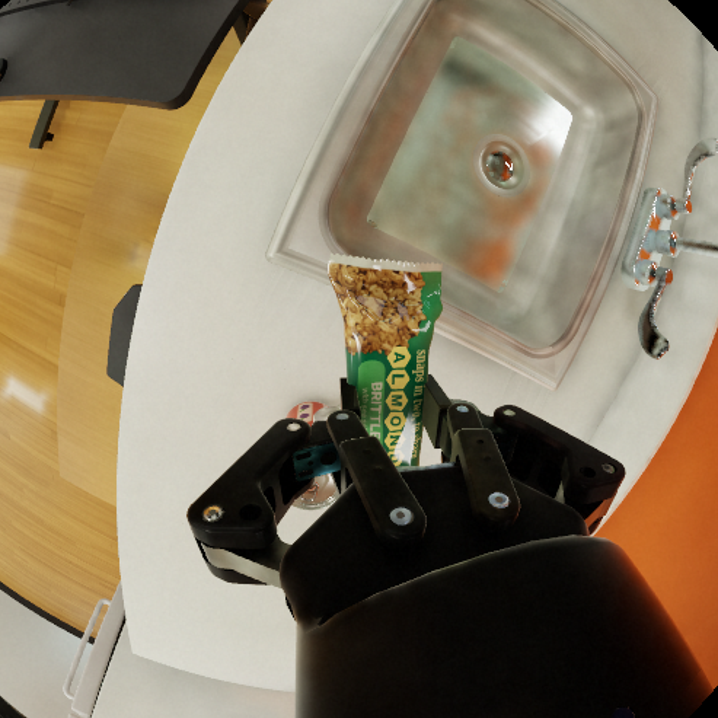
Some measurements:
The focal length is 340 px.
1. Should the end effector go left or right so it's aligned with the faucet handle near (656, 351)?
The answer is right.
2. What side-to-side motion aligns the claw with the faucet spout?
About 37.5 cm to the right.
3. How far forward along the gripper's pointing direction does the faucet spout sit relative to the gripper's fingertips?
About 7.1 cm along the axis.
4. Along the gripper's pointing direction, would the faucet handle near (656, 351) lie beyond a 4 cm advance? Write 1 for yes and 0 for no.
1
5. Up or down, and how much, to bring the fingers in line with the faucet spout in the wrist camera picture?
Go 12.4 cm up.
